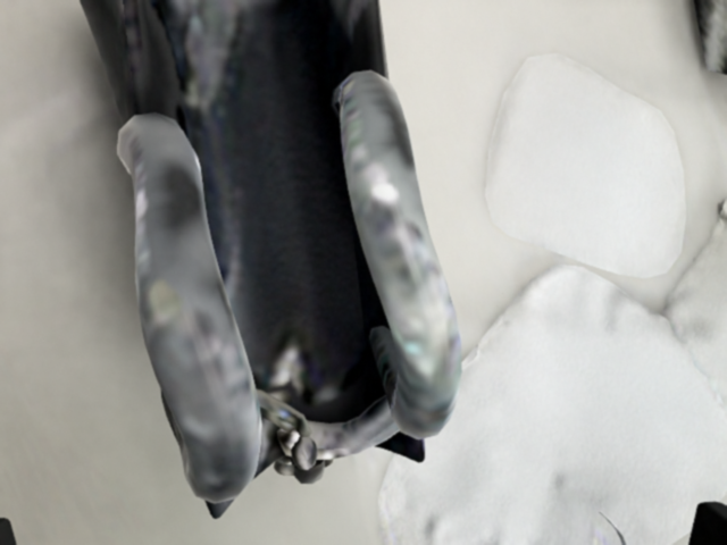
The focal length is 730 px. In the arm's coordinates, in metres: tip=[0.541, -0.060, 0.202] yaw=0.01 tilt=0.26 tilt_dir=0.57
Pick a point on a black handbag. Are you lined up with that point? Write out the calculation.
Black handbag: pixel (364, 345)
Spot straight below the gripper: (253, 261)
Offset right in the image ≈ 0.040 m
Offset up in the image ≈ -0.036 m
Image right, in the arm's axes = (cos(yaw), sin(yaw)) = (cos(0.01), sin(0.01)) = (1.000, 0.010)
Image up, in the arm's axes = (-sin(yaw), cos(yaw)) = (-0.010, 1.000)
Move = offset right * image right + offset up * image up = 0.040 * (1.000, 0.010) + (-0.036) * (-0.010, 1.000) = (0.040, -0.036) m
Target = tip + move = (0.541, -0.060) + (0.040, -0.036) = (0.581, -0.096) m
Distance to move = sqrt(0.040^2 + (-0.036)^2) = 0.054 m
Lined up (within 0.02 m)? 0.054 >= 0.02, so no
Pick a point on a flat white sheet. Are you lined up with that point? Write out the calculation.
Flat white sheet: pixel (585, 174)
Spot straight below the gripper: (253, 261)
Offset right in the image ≈ 0.200 m
Offset up in the image ≈ 0.002 m
Image right, in the arm's axes = (cos(yaw), sin(yaw)) = (cos(0.01), sin(0.01)) = (1.000, 0.010)
Image up, in the arm's axes = (-sin(yaw), cos(yaw)) = (-0.010, 1.000)
Move = offset right * image right + offset up * image up = 0.200 * (1.000, 0.010) + 0.002 * (-0.010, 1.000) = (0.200, 0.004) m
Target = tip + move = (0.541, -0.060) + (0.200, 0.004) = (0.741, -0.056) m
Distance to move = sqrt(0.200^2 + 0.004^2) = 0.200 m
Lined up (within 0.02 m)? 0.200 >= 0.02, so no
